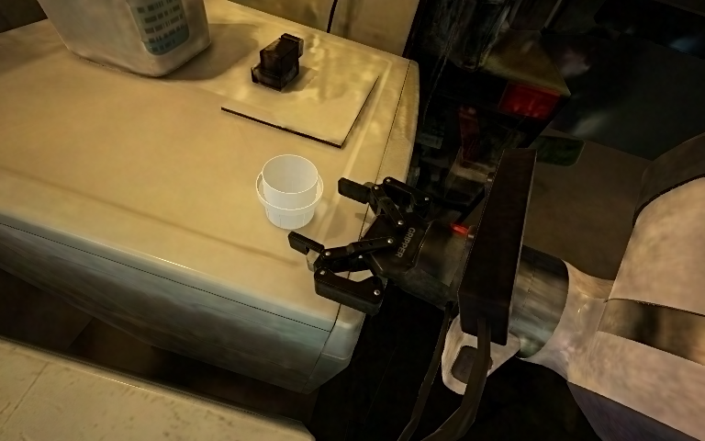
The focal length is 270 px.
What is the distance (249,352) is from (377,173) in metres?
0.463

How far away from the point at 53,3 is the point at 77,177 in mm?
279

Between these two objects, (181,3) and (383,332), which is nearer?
(181,3)

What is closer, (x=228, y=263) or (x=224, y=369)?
(x=228, y=263)

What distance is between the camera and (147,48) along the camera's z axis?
0.404 m

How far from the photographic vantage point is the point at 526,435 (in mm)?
1119

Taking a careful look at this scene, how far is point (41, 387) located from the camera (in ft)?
0.843

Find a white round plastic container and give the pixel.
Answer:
[281,178]

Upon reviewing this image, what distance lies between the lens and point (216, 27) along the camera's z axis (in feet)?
1.921

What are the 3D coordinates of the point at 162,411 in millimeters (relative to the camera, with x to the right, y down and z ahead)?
(-187, 187, 262)

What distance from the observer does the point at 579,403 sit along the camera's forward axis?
0.528ft

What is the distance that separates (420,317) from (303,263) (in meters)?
1.198

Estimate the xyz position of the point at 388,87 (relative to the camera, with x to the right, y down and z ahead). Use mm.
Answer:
(77, -283, 569)

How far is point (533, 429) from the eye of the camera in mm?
1137

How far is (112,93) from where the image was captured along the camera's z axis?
39.8 centimetres

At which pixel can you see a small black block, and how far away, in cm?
[278,62], 45.2 cm

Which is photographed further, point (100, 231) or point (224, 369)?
point (224, 369)

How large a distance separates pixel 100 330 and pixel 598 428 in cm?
151.4

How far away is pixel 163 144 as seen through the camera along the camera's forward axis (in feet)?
1.174
